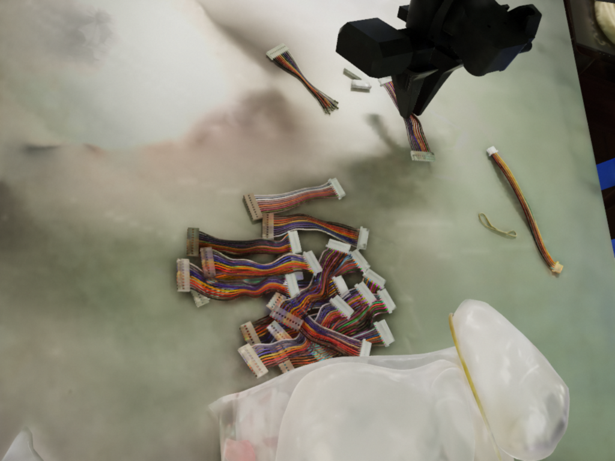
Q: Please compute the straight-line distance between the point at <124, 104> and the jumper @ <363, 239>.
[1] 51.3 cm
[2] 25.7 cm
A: [2]
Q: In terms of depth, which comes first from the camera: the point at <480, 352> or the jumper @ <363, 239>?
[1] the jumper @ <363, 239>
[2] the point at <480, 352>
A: [2]
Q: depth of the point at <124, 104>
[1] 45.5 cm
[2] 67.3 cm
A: [1]
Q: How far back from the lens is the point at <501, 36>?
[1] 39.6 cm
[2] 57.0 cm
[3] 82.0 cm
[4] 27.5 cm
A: [1]
